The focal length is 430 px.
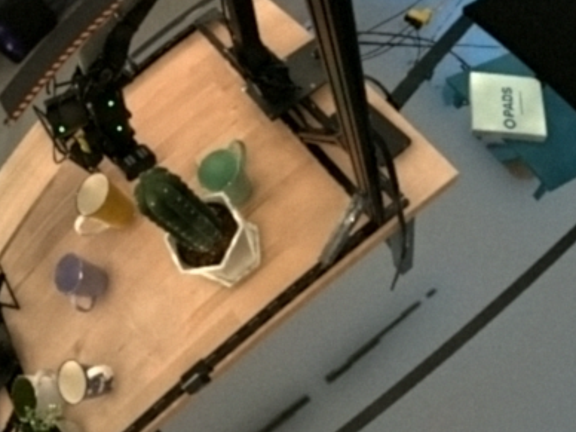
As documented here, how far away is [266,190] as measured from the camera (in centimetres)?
84.6

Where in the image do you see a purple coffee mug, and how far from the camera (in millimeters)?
[70, 281], 850 millimeters

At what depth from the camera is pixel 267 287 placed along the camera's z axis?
2.551 feet

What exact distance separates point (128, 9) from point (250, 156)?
16.48 inches

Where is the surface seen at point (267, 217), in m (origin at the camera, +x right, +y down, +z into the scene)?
(-0.039, 0.003, 0.825)

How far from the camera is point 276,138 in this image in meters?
0.88

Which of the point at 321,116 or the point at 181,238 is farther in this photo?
the point at 321,116

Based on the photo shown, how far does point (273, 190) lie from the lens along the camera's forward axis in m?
0.84

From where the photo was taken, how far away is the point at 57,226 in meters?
0.99

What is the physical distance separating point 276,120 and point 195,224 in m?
0.36

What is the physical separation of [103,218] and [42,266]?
0.951 ft

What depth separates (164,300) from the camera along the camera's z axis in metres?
0.83

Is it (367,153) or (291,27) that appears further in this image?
(291,27)

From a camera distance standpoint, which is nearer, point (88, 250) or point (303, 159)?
point (303, 159)

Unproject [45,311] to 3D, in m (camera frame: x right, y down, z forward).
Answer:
(-0.601, 0.202, 0.917)

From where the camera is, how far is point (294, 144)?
865mm

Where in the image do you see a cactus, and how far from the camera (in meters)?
(198, 226), 0.636 meters

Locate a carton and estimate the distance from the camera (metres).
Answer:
[490, 112], 1.330 metres

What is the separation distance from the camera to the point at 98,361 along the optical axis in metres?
0.83

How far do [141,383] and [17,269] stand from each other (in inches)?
20.26
